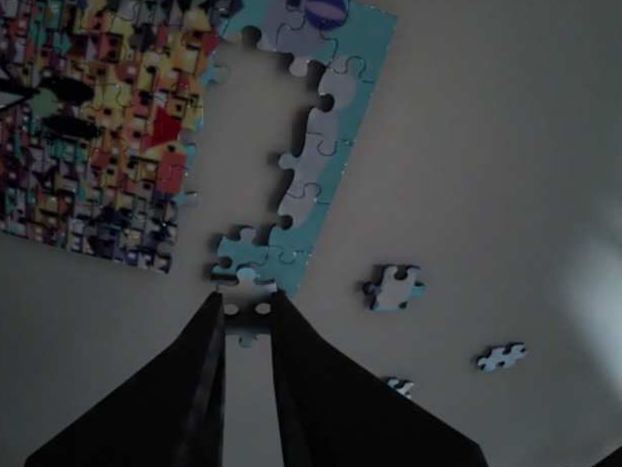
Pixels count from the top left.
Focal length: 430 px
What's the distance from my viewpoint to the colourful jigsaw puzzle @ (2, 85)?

~9.6 cm

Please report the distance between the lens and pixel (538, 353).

~19.8 cm

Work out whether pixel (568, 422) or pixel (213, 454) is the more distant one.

pixel (568, 422)

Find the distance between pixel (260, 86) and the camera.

~11.3 cm

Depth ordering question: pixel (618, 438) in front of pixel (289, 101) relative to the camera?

no

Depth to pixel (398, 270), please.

~15.3 cm

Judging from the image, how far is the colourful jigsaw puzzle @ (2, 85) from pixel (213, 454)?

~11.7 cm

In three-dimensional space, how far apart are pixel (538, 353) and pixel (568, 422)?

~11.9 cm

